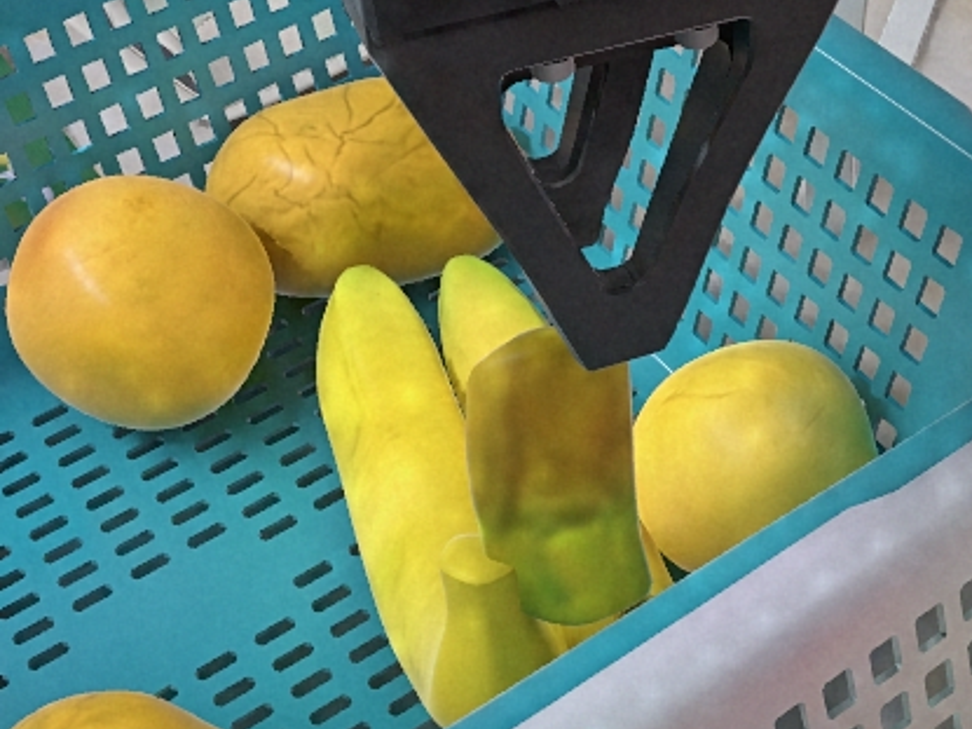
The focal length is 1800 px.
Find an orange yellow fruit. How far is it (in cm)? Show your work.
Location: (146, 256)
Endpoints: (16, 251), (259, 349)
Span in pixels = sqrt((259 - 16)^2 + (349 - 251)^2) = 262 px
Physical span: about 6.3 cm
Depth = focal length * physical span / span in pixels = 1800 * 6.3 / 262 = 43.3 cm
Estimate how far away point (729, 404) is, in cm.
38.3
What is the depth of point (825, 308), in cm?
41.4
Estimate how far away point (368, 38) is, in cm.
22.5
